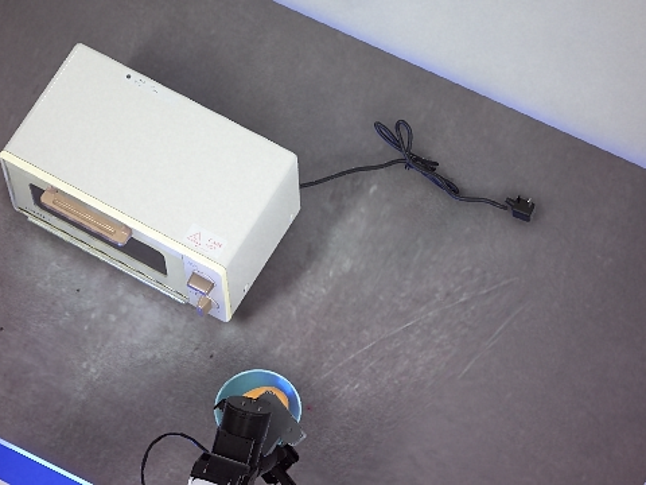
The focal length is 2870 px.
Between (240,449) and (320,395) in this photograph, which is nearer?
(240,449)

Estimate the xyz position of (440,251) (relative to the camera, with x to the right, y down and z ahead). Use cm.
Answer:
(16.8, 1.2, 410.1)

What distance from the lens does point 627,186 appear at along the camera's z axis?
4.144 metres

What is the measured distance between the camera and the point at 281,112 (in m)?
4.198

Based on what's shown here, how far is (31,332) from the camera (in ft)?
13.286

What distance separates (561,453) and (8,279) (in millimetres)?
821

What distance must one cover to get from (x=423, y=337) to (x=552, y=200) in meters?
0.286

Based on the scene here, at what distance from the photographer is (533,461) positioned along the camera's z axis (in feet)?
13.005

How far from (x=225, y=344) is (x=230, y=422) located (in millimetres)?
355

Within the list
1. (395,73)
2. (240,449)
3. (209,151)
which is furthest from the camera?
(395,73)

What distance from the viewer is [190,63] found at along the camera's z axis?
13.886 feet

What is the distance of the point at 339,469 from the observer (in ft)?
12.991

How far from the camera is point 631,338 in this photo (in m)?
4.042

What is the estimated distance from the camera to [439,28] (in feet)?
13.505

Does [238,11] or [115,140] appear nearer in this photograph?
[115,140]

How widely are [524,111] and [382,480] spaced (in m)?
0.613

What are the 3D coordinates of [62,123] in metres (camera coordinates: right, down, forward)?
(-0.359, -0.164, 3.960)
